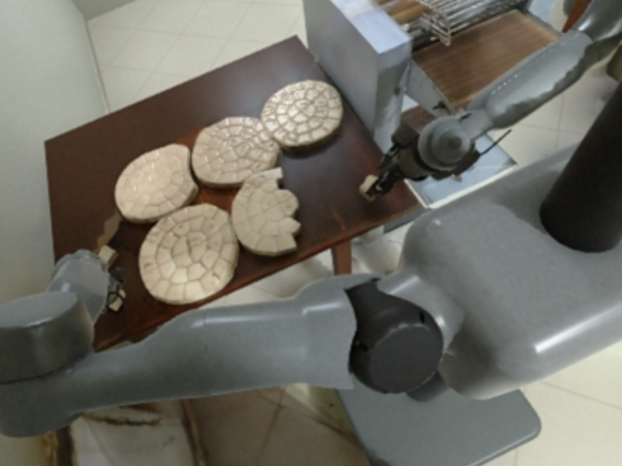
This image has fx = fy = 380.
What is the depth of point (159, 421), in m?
1.363
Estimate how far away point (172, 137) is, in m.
1.265
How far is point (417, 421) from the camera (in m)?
1.289
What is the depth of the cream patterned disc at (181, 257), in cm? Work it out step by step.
Physical size ≈ 27.0 cm
Opposite edges: (140, 271), (237, 239)
Size in the image = √((237 − 140)² + (271 − 239)²) = 102 px
Depth = focal length × physical size ÷ size in the image = 380 × 27.0 ÷ 102 = 100.6 cm
